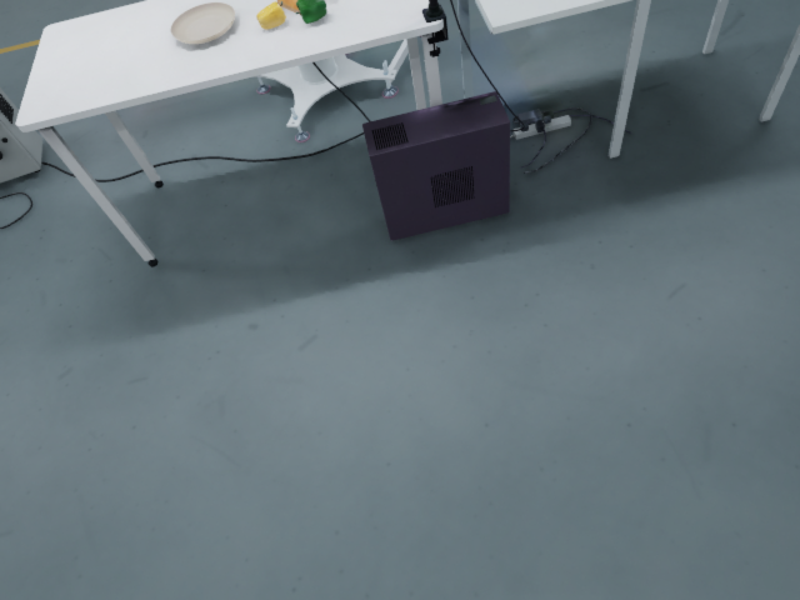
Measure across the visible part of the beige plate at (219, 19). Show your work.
True span ≈ 22.7 cm
Opposite edges: (172, 35), (234, 11)
Apparent span = sqrt((234 - 172)^2 + (35 - 11)^2) = 66 px
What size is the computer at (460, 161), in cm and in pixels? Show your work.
True span ≈ 49.5 cm
Opposite edges: (376, 182), (509, 150)
Apparent span = sqrt((509 - 376)^2 + (182 - 150)^2) = 137 px
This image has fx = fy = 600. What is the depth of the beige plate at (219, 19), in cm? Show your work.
Depth = focal length * true span / apparent span = 600 * 22.7 / 66 = 206.4 cm
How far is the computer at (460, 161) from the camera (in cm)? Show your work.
Depth = focal length * true span / apparent span = 600 * 49.5 / 137 = 216.8 cm
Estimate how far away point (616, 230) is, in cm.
231.5
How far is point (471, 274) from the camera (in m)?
2.300
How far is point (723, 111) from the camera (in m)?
2.584
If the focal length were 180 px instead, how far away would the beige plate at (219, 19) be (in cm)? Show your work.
Depth = focal length * true span / apparent span = 180 * 22.7 / 66 = 61.9 cm
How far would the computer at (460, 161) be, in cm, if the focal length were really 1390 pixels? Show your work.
Depth = focal length * true span / apparent span = 1390 * 49.5 / 137 = 502.2 cm
